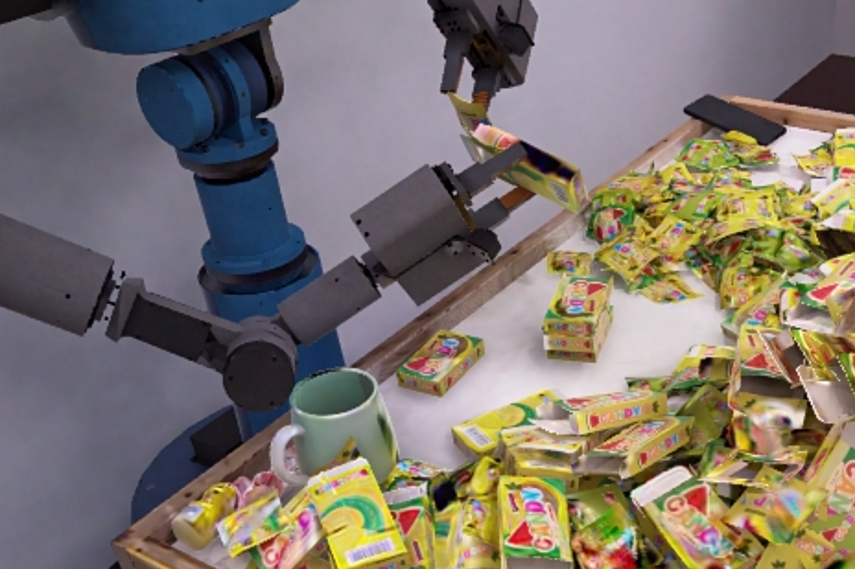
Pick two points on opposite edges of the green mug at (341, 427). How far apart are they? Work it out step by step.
Real size ≈ 9.4 cm
Endpoints: (291, 424), (394, 432)
Size in pixels = √((394 − 291)² + (432 − 424)²) = 103 px
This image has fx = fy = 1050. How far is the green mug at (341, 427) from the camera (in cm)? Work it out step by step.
Distance from the camera = focal length × real size / size in pixels = 1050 × 9.4 / 103 = 95.8 cm
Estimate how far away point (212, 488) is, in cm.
94.9
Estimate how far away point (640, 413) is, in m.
0.95
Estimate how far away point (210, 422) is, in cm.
170.3
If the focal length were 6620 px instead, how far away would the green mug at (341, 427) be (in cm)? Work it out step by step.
Distance from the camera = focal length × real size / size in pixels = 6620 × 9.4 / 103 = 604.2 cm
